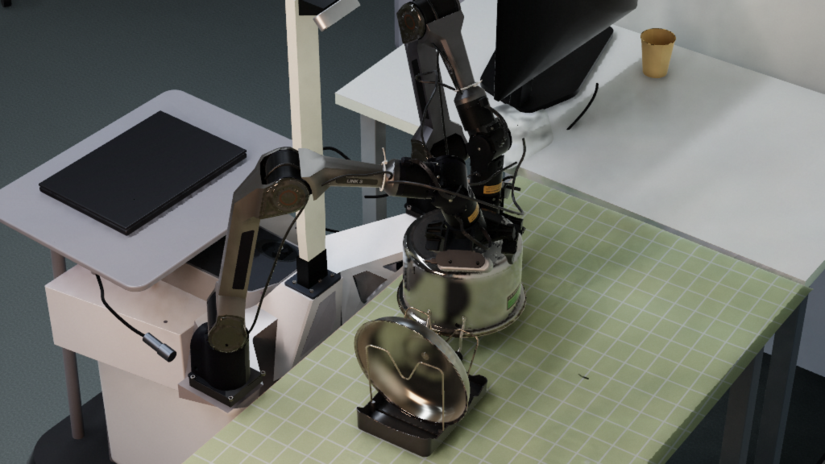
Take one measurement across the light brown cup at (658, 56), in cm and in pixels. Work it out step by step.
Physical size ≈ 10.6 cm
Opposite edges: (658, 28), (658, 78)
Size in pixels = 78 - 28 = 50 px
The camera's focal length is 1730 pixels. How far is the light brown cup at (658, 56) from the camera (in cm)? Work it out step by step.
Depth = focal length × physical size / size in pixels = 1730 × 10.6 / 50 = 366.8 cm
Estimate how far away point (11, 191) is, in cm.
320.5
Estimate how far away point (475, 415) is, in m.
2.810
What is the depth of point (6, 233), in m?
4.471
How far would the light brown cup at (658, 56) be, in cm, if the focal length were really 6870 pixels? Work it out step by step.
Depth = focal length × physical size / size in pixels = 6870 × 10.6 / 50 = 1456.4 cm
